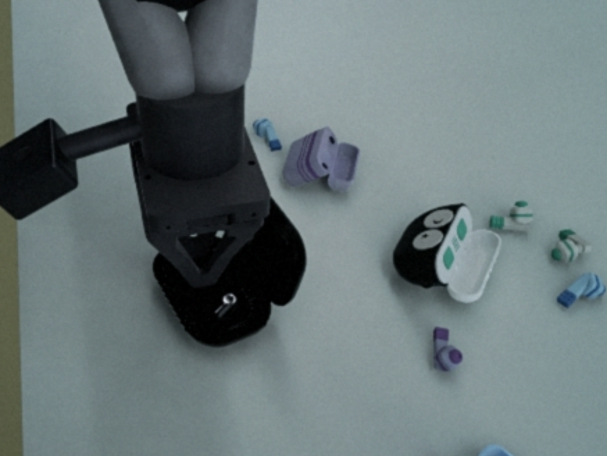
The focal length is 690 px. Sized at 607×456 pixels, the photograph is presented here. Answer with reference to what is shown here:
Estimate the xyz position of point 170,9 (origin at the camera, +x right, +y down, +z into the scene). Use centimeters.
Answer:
(-6.4, -10.4, 33.2)

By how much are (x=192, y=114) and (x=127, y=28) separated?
5.0cm

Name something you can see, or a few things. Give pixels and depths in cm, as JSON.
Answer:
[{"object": "small light blue earbud", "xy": [593, 289], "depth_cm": 48.0}, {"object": "lavender earbud case", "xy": [300, 160], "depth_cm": 53.5}, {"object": "black earbud case", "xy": [461, 269], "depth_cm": 48.5}]

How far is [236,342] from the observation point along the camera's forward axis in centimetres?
42.6

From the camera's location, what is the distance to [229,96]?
34.3 centimetres

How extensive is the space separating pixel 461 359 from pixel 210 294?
0.529 feet

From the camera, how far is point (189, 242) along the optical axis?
17.77 inches

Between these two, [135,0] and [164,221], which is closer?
[135,0]

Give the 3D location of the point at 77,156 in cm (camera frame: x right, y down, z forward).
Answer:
(-12.0, -3.8, 35.7)

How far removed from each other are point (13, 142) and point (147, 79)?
0.306 feet

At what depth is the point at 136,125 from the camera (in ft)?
1.173

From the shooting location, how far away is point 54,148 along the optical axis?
1.142 feet

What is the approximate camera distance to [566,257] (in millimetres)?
504

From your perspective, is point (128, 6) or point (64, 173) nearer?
point (128, 6)

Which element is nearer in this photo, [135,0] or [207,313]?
[135,0]

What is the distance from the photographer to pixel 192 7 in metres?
0.338

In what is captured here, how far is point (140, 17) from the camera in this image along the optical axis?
322 millimetres

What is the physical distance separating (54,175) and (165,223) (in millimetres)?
62
